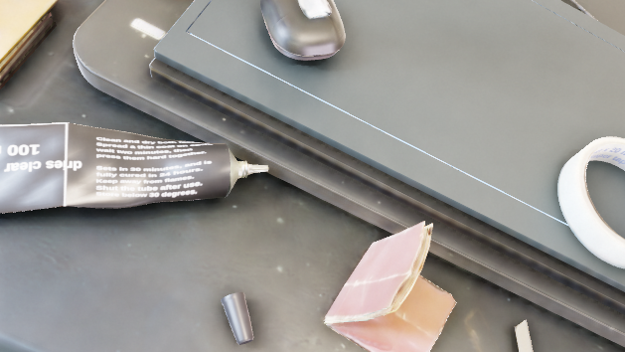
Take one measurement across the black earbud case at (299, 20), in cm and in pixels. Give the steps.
Physical size ≈ 4.7 cm
Opposite edges: (268, 31), (336, 8)
Size in the image = √((336 - 268)² + (31 - 8)²) = 72 px
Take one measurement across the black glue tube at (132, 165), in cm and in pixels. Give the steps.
Physical size ≈ 4.3 cm
Opposite edges: (131, 133), (134, 206)
Size in the image = √((134 - 131)² + (206 - 133)²) = 73 px
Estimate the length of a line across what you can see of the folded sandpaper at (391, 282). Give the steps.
Physical size ≈ 6.6 cm
Opposite edges: (359, 261), (447, 319)
Size in the image = √((447 - 359)² + (319 - 261)²) = 105 px
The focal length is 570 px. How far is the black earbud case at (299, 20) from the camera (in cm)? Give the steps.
Distance from the camera = focal length × physical size / size in the image = 570 × 4.7 / 72 = 37.2 cm
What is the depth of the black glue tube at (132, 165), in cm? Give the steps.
Distance from the camera = focal length × physical size / size in the image = 570 × 4.3 / 73 = 33.6 cm
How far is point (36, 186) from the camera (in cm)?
30.0
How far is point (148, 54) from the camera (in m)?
0.355
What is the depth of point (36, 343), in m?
0.284
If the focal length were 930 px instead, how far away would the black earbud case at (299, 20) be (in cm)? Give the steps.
Distance from the camera = focal length × physical size / size in the image = 930 × 4.7 / 72 = 60.7 cm
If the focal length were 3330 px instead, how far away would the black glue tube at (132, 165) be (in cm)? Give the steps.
Distance from the camera = focal length × physical size / size in the image = 3330 × 4.3 / 73 = 196.2 cm
